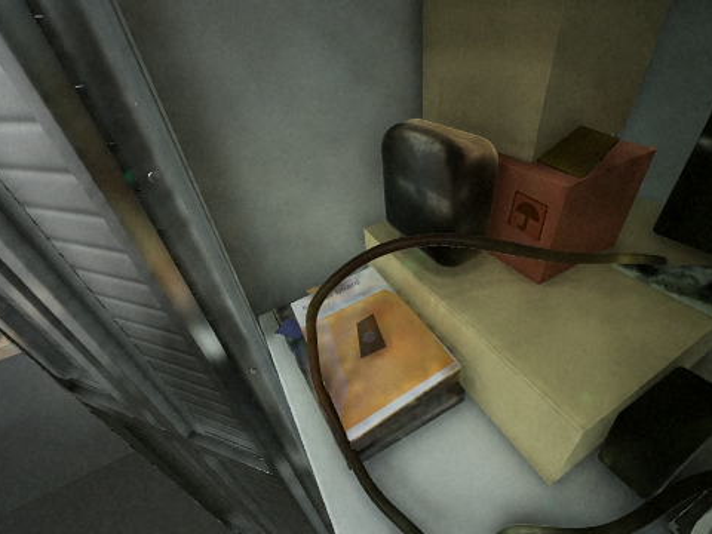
Measure the straight-line distance from the spot at pixel <427, 344> to the black rounded speaker at <451, 171>. Report lengths in inches. Just the number.
4.6
Depth to the black rounded speaker at <451, 171>, please. Report lengths in inches. Just the number.
7.3
I need to know: is the spot at pixel <427, 344> over 5 in from the camera? Reply YES or NO.
YES
